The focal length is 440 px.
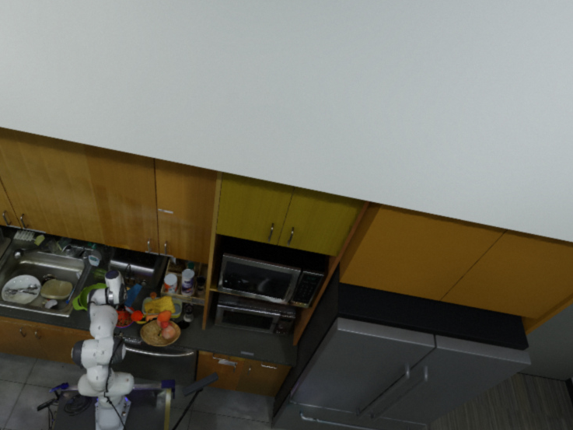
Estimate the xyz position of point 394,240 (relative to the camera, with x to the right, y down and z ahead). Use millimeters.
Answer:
(422, 100, 1727)

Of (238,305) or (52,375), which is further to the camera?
(52,375)

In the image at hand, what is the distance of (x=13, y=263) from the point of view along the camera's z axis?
9.418 feet

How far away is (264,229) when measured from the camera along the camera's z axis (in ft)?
6.317

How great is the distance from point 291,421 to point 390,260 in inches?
70.89

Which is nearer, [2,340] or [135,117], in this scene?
[135,117]

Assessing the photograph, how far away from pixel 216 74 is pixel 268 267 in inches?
46.32

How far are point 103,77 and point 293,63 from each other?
0.503m

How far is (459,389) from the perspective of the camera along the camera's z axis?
231.1cm

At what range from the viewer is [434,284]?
193.7cm

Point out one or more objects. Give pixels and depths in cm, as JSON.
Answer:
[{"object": "wicker basket", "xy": [151, 337], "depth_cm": 265.2}, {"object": "yellow cloth", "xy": [163, 303], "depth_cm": 273.0}, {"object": "cabinet door", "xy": [263, 382], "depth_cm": 310.5}]

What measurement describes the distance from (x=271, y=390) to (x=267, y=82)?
8.671ft

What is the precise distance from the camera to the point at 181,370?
117.86 inches

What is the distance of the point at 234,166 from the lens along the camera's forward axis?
53.20 inches

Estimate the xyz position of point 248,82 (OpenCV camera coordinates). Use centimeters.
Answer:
(-9.7, -33.8, 112.2)

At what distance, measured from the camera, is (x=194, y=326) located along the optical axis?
2759 mm

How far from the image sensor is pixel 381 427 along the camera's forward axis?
9.709ft

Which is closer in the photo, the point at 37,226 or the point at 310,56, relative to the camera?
the point at 310,56
